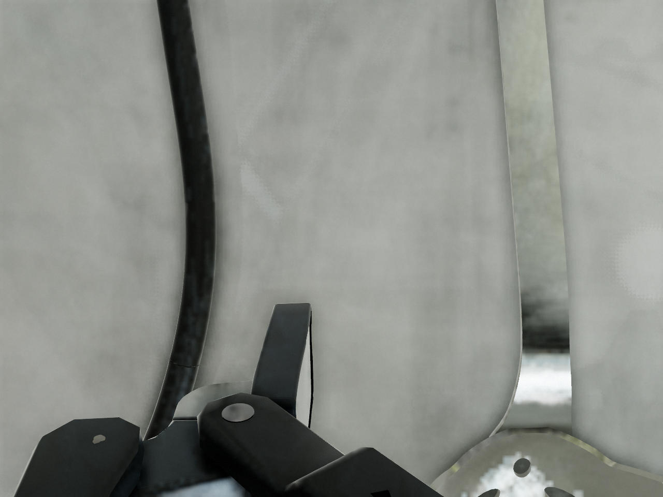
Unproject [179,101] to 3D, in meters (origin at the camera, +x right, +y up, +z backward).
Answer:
(-0.032, 0.031, -0.167)

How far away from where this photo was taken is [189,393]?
12.7cm

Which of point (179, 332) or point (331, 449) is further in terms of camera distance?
point (179, 332)

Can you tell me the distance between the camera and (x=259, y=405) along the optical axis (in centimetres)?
11.3

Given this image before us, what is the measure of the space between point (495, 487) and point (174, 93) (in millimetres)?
111

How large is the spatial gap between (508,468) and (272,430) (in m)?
0.086

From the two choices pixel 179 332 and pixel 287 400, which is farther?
pixel 179 332

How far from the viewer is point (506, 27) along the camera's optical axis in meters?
0.168

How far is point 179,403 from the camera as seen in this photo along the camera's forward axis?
12.5cm

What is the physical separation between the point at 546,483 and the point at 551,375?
0.035m

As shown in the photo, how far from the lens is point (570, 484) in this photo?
175mm

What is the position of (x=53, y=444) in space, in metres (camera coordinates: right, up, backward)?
(-0.037, -0.026, -0.105)

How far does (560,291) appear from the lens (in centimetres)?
15.5

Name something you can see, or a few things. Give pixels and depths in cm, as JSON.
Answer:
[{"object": "power cord", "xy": [179, 366], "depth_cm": 17.2}, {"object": "steel pasta server", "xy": [535, 390], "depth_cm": 15.7}]

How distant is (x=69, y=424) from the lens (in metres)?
0.110

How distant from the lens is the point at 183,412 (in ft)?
0.400

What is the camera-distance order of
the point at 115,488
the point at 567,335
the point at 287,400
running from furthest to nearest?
the point at 567,335, the point at 287,400, the point at 115,488
